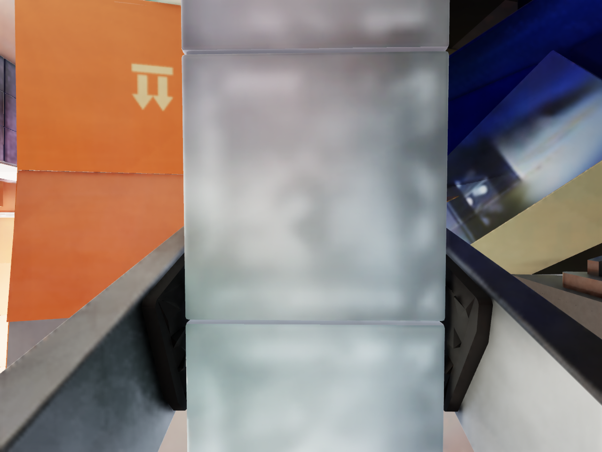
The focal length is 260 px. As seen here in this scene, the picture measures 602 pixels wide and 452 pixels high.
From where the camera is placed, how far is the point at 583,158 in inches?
23.84

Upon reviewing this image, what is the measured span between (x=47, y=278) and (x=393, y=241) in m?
0.294

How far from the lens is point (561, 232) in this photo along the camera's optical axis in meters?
0.579

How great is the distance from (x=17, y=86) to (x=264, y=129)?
13.12 inches

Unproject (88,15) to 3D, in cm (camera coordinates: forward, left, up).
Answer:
(24.7, 19.8, 19.7)

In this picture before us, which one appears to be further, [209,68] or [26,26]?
[26,26]

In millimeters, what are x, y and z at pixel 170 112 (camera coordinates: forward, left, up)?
(261, 129, 112)

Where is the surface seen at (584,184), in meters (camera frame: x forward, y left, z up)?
(0.504, -0.539, 0.079)

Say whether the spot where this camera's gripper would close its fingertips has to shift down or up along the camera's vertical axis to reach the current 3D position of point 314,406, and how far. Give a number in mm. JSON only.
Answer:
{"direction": "down", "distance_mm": 25}

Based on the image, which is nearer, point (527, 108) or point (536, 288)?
point (536, 288)

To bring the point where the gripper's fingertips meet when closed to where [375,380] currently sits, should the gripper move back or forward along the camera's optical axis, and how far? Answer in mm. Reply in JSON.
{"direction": "back", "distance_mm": 38}

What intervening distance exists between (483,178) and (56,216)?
0.973m

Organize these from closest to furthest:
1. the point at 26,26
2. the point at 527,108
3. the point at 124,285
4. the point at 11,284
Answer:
the point at 124,285
the point at 11,284
the point at 26,26
the point at 527,108

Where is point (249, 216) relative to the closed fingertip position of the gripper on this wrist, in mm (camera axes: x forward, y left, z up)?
(-38, 11, 6)

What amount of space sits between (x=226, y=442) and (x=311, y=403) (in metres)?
0.016

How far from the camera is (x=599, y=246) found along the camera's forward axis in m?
0.811

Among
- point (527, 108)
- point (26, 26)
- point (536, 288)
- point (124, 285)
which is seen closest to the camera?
point (124, 285)

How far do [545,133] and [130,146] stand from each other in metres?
0.907

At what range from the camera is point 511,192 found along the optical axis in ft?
2.408

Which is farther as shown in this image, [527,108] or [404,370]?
[527,108]

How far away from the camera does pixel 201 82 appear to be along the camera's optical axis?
43mm

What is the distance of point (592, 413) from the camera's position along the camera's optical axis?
0.024 meters

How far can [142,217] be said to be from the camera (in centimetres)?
24.8

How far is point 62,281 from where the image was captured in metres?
0.224

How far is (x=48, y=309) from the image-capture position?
0.218 meters

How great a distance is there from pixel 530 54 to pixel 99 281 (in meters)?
1.090

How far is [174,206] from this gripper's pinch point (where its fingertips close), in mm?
216
